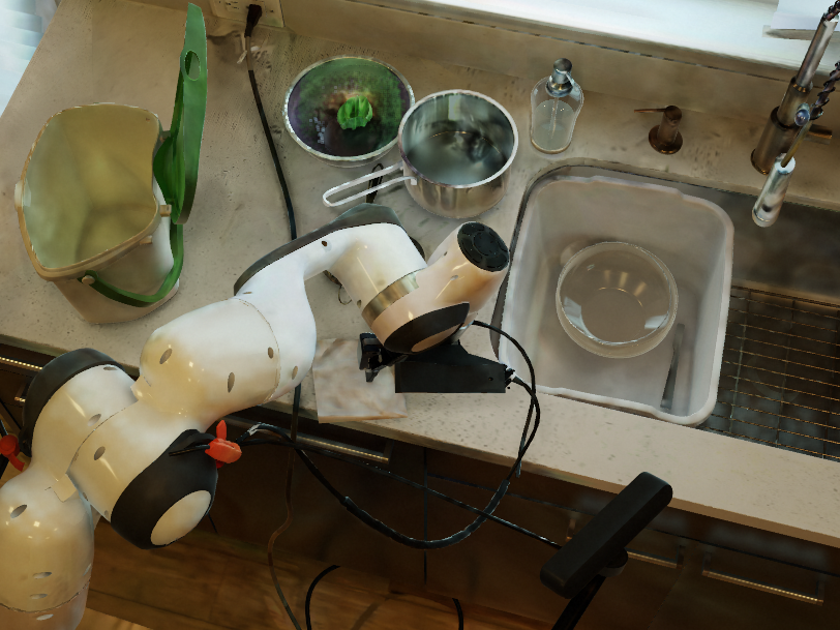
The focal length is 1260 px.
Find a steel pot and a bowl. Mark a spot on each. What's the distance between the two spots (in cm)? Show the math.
Steel pot: pixel (447, 154), depth ≈ 191.6 cm
Bowl: pixel (594, 302), depth ≈ 203.3 cm
Gap in the image plane ≈ 33.6 cm
Depth gap = 203.3 - 191.6 = 11.7 cm
Total distance = √(gap in the image plane² + depth gap²) = √(33.6² + 11.7²) = 35.6 cm
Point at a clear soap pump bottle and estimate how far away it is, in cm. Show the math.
Pixel: (561, 119)
Opposite edges: (531, 111), (575, 120)
Size in the image = √((575 - 531)² + (120 - 111)²) = 45 px
True size ≈ 6.5 cm
Distance = focal length · true size / size in the image = 1260 · 6.5 / 45 = 182.0 cm
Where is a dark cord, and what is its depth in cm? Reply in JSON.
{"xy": [253, 11], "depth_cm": 200.6}
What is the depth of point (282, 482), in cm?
207.6
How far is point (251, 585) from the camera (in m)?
2.515
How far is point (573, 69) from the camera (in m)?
1.949
